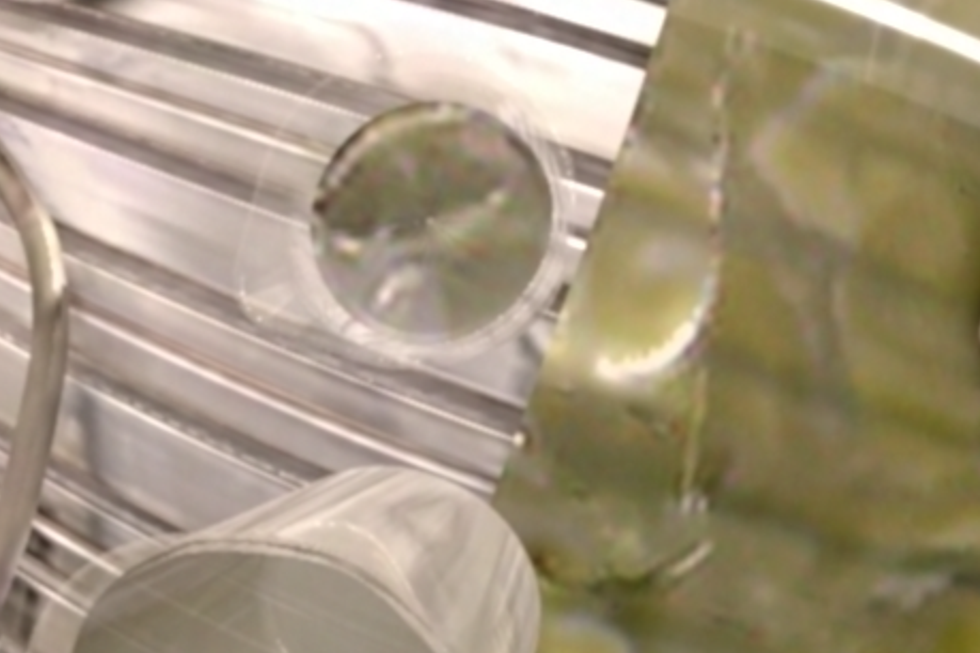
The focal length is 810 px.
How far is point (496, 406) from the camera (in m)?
0.25
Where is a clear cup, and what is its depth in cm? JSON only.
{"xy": [472, 186], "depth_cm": 19.0}
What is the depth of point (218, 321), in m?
0.25
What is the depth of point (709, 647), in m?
0.22
